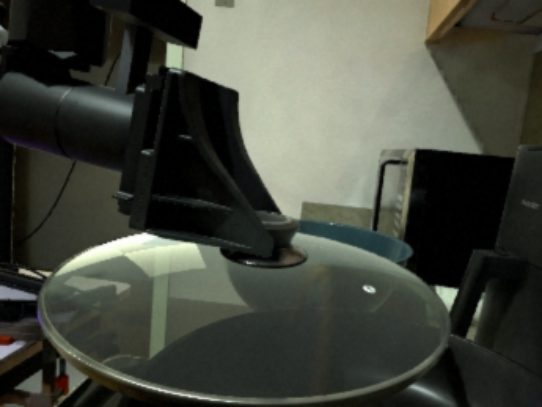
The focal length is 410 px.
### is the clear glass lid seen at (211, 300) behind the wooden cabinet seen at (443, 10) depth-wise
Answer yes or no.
no

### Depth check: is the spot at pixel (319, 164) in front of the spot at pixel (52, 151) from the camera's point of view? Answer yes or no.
no

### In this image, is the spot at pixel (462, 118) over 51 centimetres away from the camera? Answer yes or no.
yes

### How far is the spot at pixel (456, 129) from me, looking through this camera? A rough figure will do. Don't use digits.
one hundred thirteen centimetres

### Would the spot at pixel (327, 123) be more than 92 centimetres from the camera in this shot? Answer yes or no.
yes

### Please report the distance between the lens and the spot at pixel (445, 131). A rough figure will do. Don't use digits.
one hundred thirteen centimetres

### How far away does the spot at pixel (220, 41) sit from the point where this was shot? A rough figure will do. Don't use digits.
one hundred nineteen centimetres

